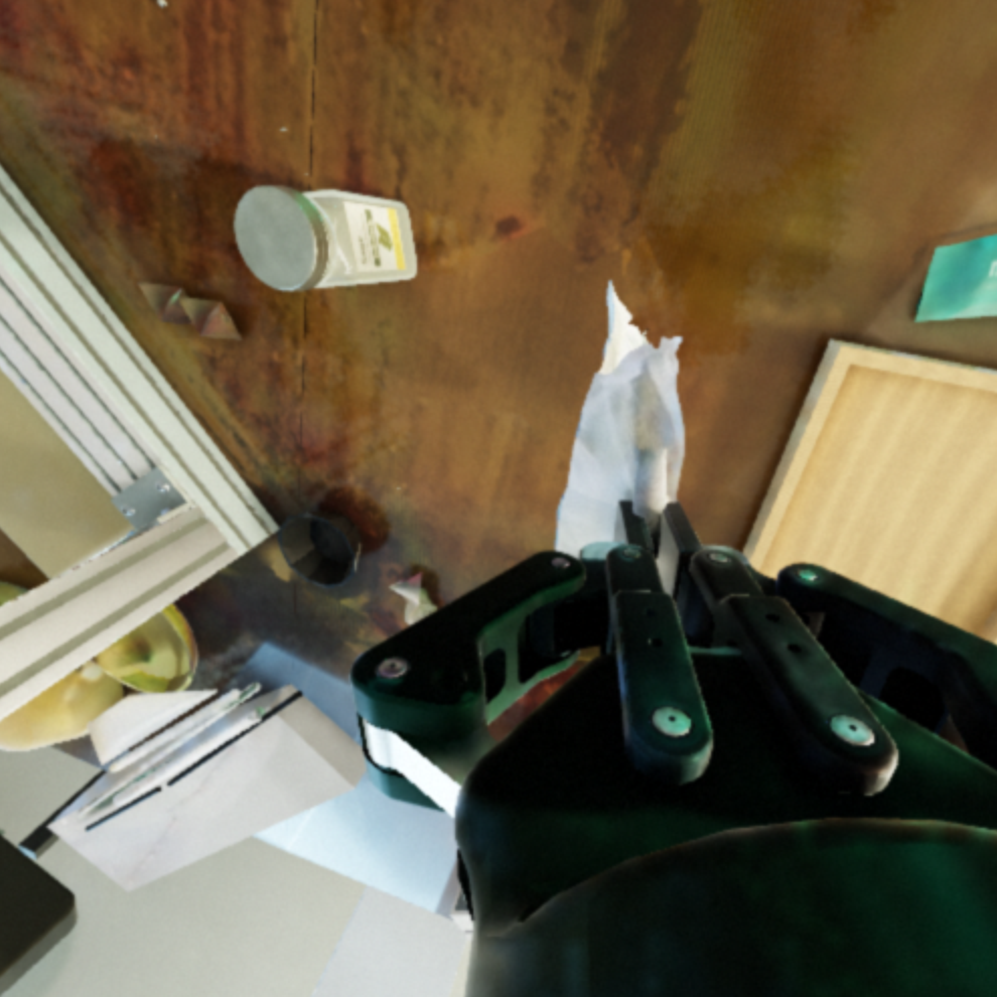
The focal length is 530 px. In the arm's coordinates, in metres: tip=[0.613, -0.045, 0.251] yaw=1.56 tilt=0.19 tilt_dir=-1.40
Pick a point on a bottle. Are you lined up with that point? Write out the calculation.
Bottle: at (357, 256)
Spot straight below the gripper: (663, 391)
Error right in the image ≈ -0.165 m
Error up in the image ≈ 0.072 m
Image right, in the arm's axes = (cos(yaw), sin(yaw)) = (cos(1.56), sin(1.56)) = (0.011, 1.000)
Image up, in the arm's axes = (-sin(yaw), cos(yaw)) = (-1.000, 0.011)
Move = error right × image right + error up × image up = -0.165 × (0.011, 1.000) + 0.072 × (-1.000, 0.011) = (-0.074, -0.164) m
Goal = tip + move = (0.613, -0.045) + (-0.074, -0.164) = (0.539, -0.209) m
Length of the move = √((-0.074)² + (-0.164)²) = 0.180 m
Lined up (within 0.02 m)? 0.180 ≥ 0.02, so no
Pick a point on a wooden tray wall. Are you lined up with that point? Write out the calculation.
Wooden tray wall: at (816, 415)
Spot straight below the gripper: (663, 391)
Error right in the image ≈ 0.088 m
Error up in the image ≈ -0.002 m
Image right, in the arm's axes = (cos(yaw), sin(yaw)) = (cos(1.56), sin(1.56)) = (0.011, 1.000)
Image up, in the arm's axes = (-sin(yaw), cos(yaw)) = (-1.000, 0.011)
Move = error right × image right + error up × image up = 0.088 × (0.011, 1.000) + (-0.002) × (-1.000, 0.011) = (0.003, 0.088) m
Goal = tip + move = (0.613, -0.045) + (0.003, 0.088) = (0.616, 0.043) m
Length of the move = √(0.003² + 0.088²) = 0.088 m
Lined up (within 0.02 m)? 0.088 ≥ 0.02, so no
